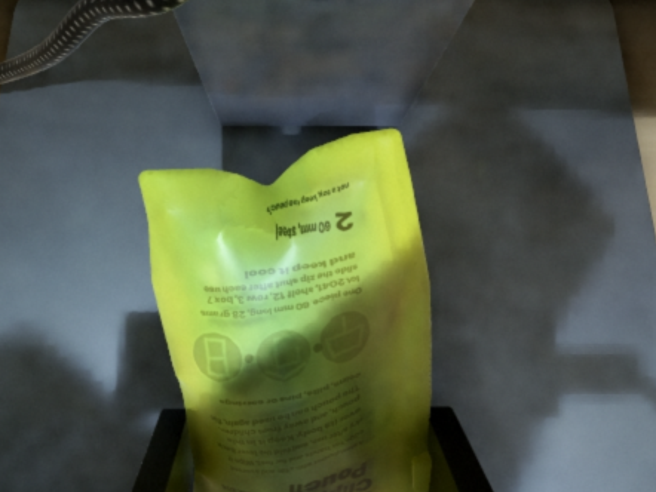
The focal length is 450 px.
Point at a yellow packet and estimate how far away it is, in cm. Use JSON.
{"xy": [346, 406], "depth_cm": 9.9}
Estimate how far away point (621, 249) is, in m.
0.160
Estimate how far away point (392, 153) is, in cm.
9.3
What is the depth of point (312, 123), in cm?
17.2
